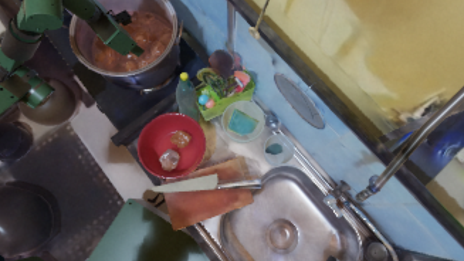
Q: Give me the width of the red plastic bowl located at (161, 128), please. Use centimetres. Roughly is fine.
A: 20
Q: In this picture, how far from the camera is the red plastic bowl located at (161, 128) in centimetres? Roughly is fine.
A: 93
